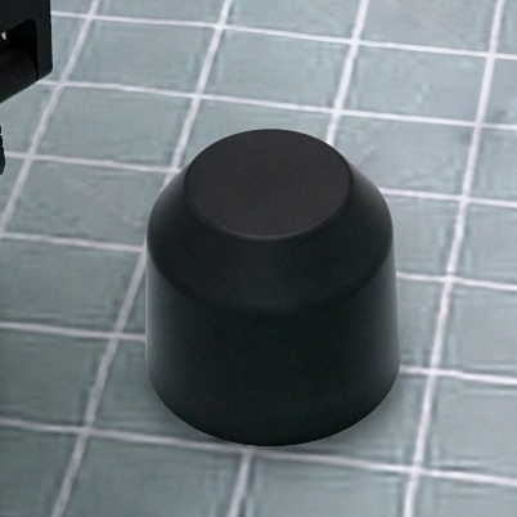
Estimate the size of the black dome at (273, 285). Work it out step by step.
Real size ≈ 9.0 cm
Edge pixels: (273, 128), (273, 446)
Size in the image = 446 - 128 = 318 px
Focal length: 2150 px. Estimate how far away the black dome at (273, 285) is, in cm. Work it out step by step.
Depth = focal length × real size / size in the image = 2150 × 9.0 / 318 = 60.8 cm
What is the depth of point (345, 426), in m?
0.617
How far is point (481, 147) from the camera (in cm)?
70.6
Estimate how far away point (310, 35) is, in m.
0.749
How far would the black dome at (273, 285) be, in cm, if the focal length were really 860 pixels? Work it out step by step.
Depth = focal length × real size / size in the image = 860 × 9.0 / 318 = 24.3 cm
